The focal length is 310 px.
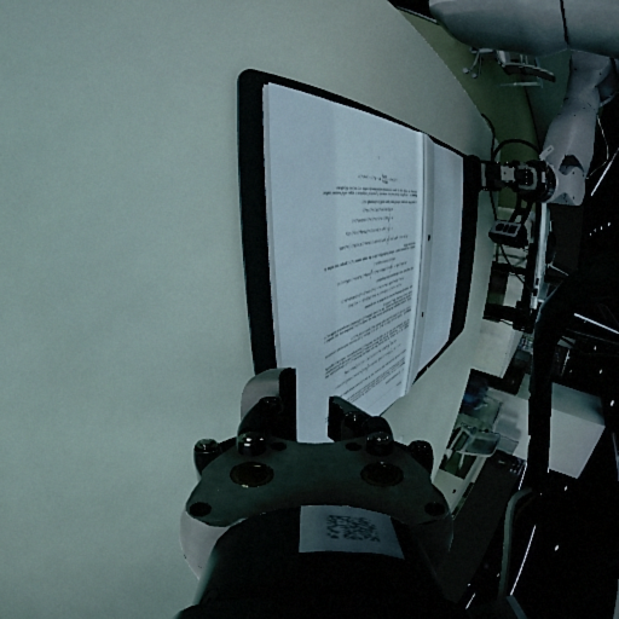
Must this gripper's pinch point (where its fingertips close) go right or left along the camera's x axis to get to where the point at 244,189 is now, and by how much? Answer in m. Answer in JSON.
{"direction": "left", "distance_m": 0.036}

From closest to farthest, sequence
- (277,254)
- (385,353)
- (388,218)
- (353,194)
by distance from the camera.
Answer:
(277,254) < (353,194) < (388,218) < (385,353)

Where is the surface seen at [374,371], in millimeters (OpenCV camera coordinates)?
(63, 60, 293)

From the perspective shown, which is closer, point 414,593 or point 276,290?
point 414,593

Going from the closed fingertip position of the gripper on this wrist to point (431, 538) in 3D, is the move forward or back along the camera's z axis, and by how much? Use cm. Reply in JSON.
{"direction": "back", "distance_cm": 12.5}

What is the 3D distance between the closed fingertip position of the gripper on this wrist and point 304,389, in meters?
0.036

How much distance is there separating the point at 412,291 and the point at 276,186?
203mm

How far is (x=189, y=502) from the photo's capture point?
6.8cm

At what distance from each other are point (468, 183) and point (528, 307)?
39.4cm

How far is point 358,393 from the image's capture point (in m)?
0.283

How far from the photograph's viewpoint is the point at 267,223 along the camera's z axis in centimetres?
16.9

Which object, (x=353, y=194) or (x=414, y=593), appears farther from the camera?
(x=353, y=194)

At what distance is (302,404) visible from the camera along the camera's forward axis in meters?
0.222

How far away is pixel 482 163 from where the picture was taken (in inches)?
15.95

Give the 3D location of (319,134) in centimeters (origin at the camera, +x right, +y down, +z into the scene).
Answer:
(0.6, -10.9, 17.3)

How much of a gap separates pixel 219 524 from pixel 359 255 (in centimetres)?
20.4

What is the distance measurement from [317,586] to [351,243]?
209 millimetres

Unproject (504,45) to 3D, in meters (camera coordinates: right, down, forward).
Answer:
(0.293, -0.396, 0.278)

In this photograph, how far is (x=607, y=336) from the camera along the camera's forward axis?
570 millimetres

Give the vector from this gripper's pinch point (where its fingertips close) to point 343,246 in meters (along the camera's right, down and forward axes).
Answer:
(0.023, -0.104, 0.033)

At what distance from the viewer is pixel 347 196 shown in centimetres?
20.6

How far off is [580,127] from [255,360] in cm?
67.8

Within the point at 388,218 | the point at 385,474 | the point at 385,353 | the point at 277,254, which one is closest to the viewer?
the point at 385,474

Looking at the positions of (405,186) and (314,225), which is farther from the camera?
(405,186)

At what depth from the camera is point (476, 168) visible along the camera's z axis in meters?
0.406

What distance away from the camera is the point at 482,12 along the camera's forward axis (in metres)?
0.225

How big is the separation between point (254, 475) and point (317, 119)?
18.9cm
